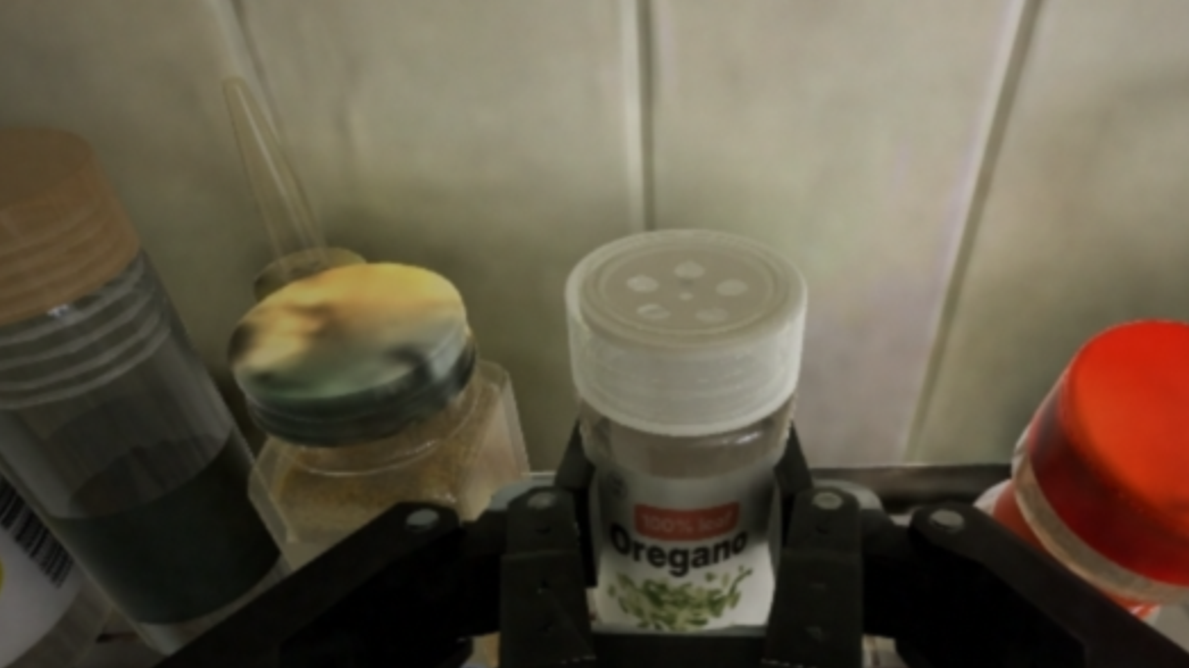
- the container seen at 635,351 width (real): 4.0 cm.
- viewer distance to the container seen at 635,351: 12.2 cm.
